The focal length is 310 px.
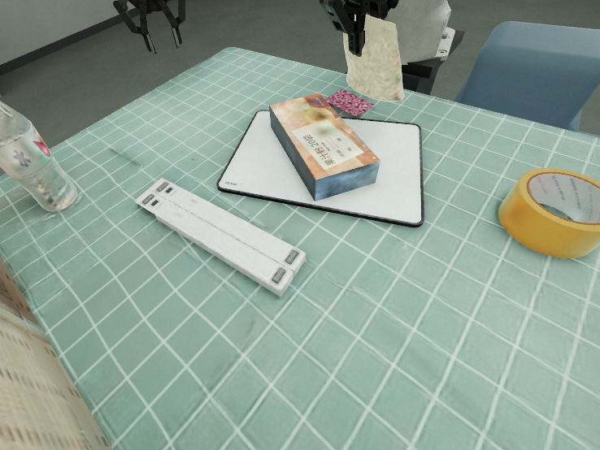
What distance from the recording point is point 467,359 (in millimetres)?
358

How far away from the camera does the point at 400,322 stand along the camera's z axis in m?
0.375

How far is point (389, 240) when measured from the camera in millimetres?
433

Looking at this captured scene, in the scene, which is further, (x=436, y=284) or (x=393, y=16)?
(x=393, y=16)

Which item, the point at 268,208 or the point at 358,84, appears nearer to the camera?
the point at 268,208

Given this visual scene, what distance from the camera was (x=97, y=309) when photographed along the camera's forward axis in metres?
0.364

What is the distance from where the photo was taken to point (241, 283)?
391 millimetres

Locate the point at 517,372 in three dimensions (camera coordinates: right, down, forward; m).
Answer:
(0.191, 0.128, 0.355)

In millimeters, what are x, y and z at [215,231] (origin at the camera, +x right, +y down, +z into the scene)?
(-122, 5, 412)

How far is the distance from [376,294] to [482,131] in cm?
36.2

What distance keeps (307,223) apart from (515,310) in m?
0.236

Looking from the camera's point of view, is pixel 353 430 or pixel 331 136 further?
pixel 331 136

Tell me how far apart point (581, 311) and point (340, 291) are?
23.7cm

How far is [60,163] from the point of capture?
512mm

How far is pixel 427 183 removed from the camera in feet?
1.613

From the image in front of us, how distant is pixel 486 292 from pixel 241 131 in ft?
1.427

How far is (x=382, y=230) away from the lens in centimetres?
44.2
